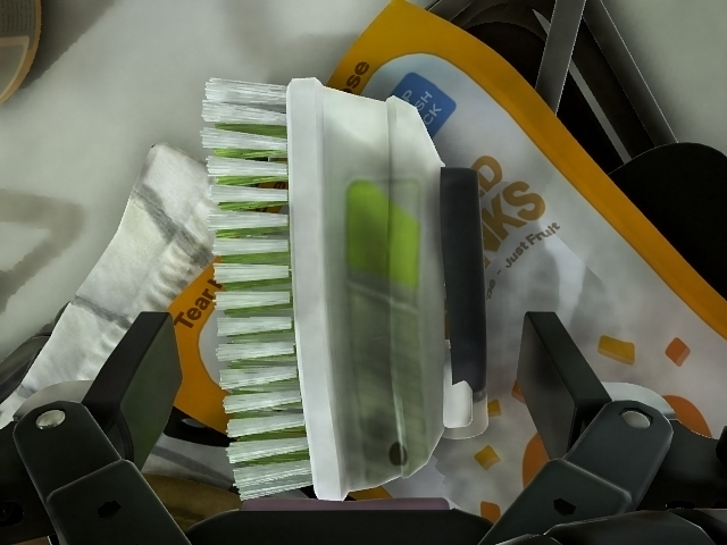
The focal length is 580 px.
Estimate how far from the lens point (694, 169) is.
Answer:
16 centimeters.
distance camera the grate near (640, 92)
Answer:
19 centimeters.
Figure out whether point (581, 70) or point (365, 483) is nearer the camera.
Answer:
Point (365, 483).
Which has the lower depth value, point (142, 41) or point (512, 117)?
Answer:
Point (512, 117).
Distance between point (581, 70) and the grate near (640, 92) please
Answer:
2 centimeters.
